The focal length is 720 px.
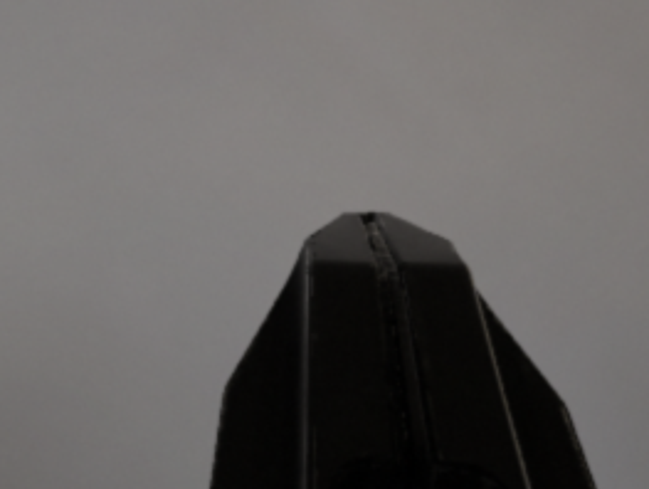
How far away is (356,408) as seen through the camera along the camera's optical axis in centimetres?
6.2

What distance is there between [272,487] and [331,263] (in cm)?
2.5

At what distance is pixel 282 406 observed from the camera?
2.75 inches

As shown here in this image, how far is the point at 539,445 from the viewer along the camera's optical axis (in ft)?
0.221

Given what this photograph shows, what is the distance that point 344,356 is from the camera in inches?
2.62

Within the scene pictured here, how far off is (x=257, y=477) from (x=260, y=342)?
17 millimetres

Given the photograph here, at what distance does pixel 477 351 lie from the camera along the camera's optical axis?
0.067 m

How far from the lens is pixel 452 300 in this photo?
73 mm

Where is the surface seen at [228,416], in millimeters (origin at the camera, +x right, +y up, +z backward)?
(-9, -16, -68)

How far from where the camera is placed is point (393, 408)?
0.063m

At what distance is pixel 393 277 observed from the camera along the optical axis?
77mm

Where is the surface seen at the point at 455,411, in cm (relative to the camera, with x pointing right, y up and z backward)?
(1.1, -1.4, -6.1)

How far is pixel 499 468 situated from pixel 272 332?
2.9cm

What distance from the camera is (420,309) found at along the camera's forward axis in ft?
0.234

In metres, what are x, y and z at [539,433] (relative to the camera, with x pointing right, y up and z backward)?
(0.019, -0.017, -0.068)
